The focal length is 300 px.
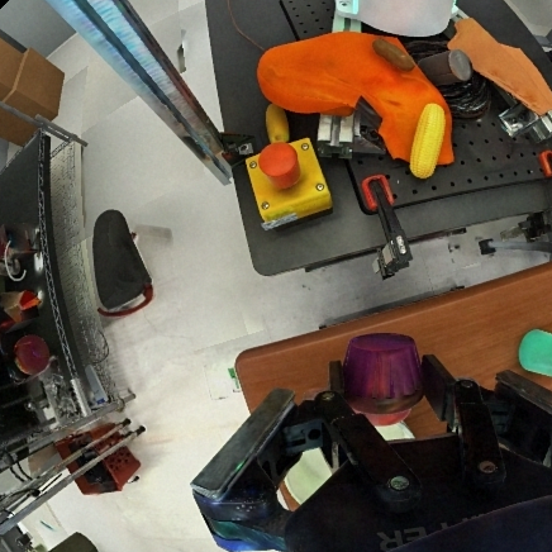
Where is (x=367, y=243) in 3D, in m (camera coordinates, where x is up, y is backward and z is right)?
(0.038, -0.331, 0.104)

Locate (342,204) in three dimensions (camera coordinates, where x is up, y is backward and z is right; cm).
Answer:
(8.5, -34.0, 7.6)

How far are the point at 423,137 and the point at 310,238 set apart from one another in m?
0.173

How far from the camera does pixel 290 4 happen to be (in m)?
0.369

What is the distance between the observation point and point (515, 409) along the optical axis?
0.089 m

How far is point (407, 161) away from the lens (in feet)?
1.006

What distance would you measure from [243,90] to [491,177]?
1.167 ft

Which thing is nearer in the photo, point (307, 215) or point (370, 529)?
point (370, 529)

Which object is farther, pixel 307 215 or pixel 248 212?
pixel 248 212

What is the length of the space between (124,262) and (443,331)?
1.155 metres

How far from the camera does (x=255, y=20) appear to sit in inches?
15.45

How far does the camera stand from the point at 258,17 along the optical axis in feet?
1.287

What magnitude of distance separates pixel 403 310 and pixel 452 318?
5.3 cm

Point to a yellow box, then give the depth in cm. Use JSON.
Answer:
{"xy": [285, 201], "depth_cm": 29.4}

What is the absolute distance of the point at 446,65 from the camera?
0.250 meters

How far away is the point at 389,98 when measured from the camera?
294mm

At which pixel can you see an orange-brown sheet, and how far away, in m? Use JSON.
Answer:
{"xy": [483, 52], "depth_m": 0.256}

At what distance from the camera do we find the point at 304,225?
1.139 feet

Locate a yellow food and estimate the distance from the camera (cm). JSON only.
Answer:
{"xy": [419, 156], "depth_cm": 28.2}

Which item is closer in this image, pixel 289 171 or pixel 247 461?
pixel 247 461
